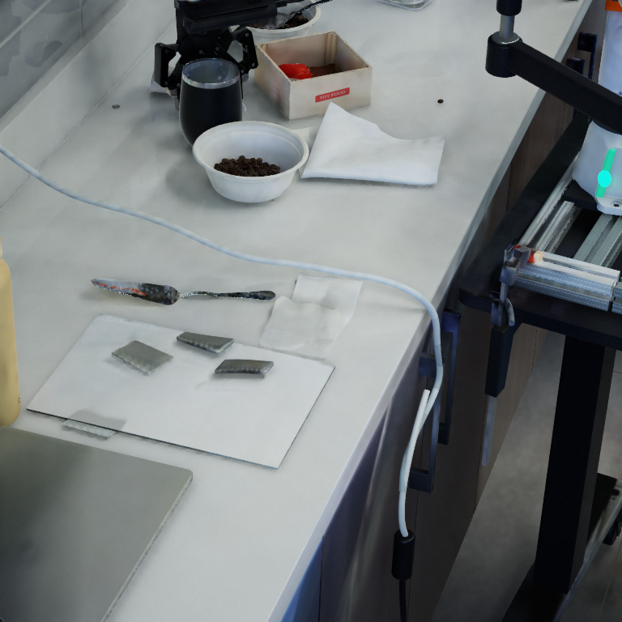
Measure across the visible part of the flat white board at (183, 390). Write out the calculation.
Physical size ~ 30.1 cm
Opposite edges: (58, 366), (308, 414)
Apparent size = sqrt((308 - 58)**2 + (414 - 366)**2) = 255 px
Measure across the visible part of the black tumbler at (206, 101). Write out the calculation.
Physical size ~ 8.5 cm
Opposite edges: (179, 103), (241, 99)
Apparent size = sqrt((241 - 179)**2 + (103 - 99)**2) = 62 px
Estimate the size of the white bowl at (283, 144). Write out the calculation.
Physical size ~ 14.3 cm
Opposite edges: (197, 161), (305, 161)
Apparent size = 305 - 197 = 108 px
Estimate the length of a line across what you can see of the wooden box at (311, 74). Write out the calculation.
Physical size ~ 17.5 cm
Opposite edges: (257, 85), (370, 64)
Apparent size = sqrt((370 - 257)**2 + (85 - 64)**2) = 115 px
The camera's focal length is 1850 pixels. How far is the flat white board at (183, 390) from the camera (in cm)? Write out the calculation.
Distance from the camera = focal length * physical size / apparent size = 1850 * 30.1 / 255 = 218.4 cm
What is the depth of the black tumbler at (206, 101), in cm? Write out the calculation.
Distance from the camera = focal length * physical size / apparent size = 1850 * 8.5 / 62 = 253.6 cm
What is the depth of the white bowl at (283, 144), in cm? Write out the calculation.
Distance from the camera = focal length * physical size / apparent size = 1850 * 14.3 / 108 = 245.0 cm
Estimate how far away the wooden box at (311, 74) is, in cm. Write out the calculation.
Distance from the camera = focal length * physical size / apparent size = 1850 * 17.5 / 115 = 281.5 cm
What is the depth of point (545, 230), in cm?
244.2
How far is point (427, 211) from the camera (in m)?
2.46
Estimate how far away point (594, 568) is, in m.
3.17
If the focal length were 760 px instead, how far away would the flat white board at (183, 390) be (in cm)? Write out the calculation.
Distance from the camera = focal length * physical size / apparent size = 760 * 30.1 / 255 = 89.7 cm
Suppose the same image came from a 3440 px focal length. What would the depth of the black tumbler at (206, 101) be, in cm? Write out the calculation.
Distance from the camera = focal length * physical size / apparent size = 3440 * 8.5 / 62 = 471.6 cm
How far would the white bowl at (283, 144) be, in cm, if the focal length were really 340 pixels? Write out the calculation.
Distance from the camera = focal length * physical size / apparent size = 340 * 14.3 / 108 = 45.0 cm
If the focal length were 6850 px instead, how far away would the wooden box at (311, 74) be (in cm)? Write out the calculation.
Distance from the camera = focal length * physical size / apparent size = 6850 * 17.5 / 115 = 1042.4 cm
